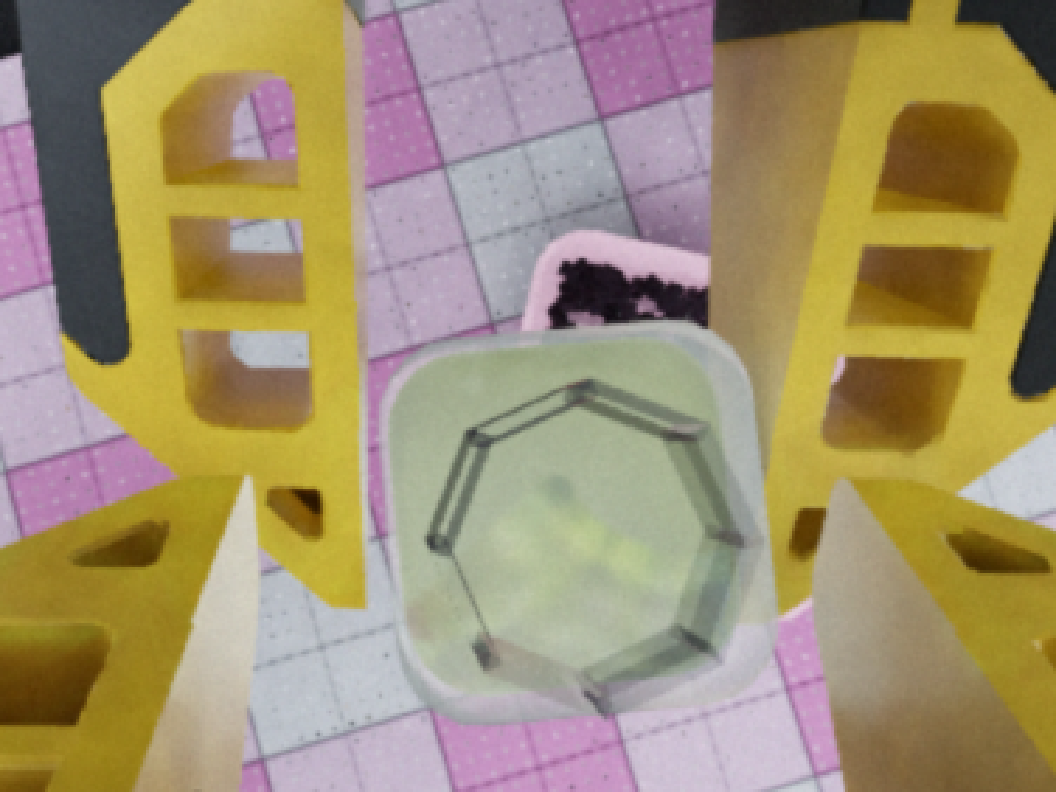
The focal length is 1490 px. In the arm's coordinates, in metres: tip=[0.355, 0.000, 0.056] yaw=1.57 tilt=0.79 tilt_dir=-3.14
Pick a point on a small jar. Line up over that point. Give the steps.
Small jar: pixel (554, 470)
Spot straight below the gripper: (522, 515)
Offset right in the picture ≈ 0.003 m
Offset up in the picture ≈ 0.004 m
Picture right, in the arm's axes = (cos(yaw), sin(yaw)) = (cos(1.57), sin(1.57)) = (0.001, 1.000)
Picture up, in the arm's axes = (-sin(yaw), cos(yaw)) = (-1.000, 0.001)
Move = offset right × picture right + offset up × picture up = 0.003 × (0.001, 1.000) + 0.004 × (-1.000, 0.001) = (-0.004, 0.003) m
Goal = tip + move = (0.355, 0.000) + (-0.004, 0.003) = (0.351, 0.003) m
Distance to move = √((-0.004)² + 0.003²) = 0.005 m
Already lined up (within 0.02 m)? 0.005 < 0.02, so yes
